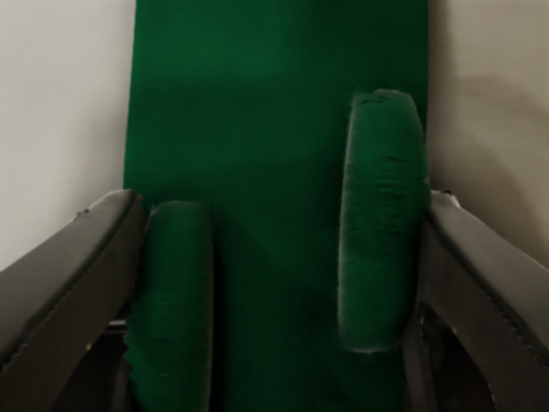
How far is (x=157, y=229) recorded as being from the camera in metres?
0.076

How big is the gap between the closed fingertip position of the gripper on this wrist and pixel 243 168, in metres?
0.009

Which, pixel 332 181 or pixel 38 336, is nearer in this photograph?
pixel 38 336

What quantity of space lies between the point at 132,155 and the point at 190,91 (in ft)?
0.038

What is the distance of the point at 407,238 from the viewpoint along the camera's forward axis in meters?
0.070

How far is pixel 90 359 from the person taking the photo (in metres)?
0.072

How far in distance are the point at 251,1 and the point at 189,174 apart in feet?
0.083

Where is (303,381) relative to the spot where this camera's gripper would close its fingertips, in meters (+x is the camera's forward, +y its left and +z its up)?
(0.001, -0.004, -0.020)

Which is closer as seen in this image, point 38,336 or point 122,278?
point 38,336

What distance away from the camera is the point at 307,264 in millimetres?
84

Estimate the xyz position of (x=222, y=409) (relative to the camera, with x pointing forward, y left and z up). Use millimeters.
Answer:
(84, 7, -27)

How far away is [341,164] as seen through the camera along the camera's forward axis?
0.085 meters

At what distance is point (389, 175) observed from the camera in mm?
71

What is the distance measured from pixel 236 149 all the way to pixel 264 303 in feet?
0.069

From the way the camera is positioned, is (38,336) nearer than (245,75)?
Yes

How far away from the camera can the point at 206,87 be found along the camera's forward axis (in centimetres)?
8.6

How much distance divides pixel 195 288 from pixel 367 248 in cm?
2.0

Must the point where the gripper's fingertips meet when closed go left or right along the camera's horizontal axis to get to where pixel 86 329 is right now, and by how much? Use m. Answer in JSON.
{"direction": "left", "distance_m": 0.017}

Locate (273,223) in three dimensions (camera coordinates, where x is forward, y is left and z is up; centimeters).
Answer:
(8.5, 0.0, -0.2)

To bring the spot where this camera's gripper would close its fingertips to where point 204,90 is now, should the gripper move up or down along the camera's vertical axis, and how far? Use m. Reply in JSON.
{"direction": "up", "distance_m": 0.019}

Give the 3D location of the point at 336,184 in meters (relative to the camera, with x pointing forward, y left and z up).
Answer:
(0.085, -0.008, 0.003)

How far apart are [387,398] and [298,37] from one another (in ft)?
0.165

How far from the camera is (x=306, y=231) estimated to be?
0.085 metres

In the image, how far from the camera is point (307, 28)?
0.282 feet
